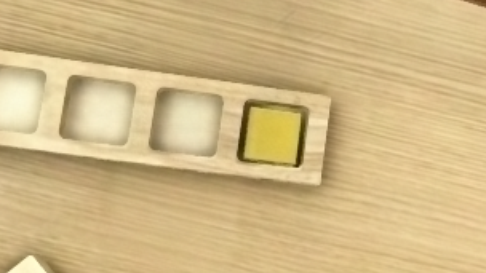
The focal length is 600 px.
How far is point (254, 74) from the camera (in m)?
0.366
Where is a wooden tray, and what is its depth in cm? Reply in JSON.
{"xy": [151, 123], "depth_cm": 34.3}
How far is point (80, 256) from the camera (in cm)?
34.6
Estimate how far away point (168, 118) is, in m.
0.355
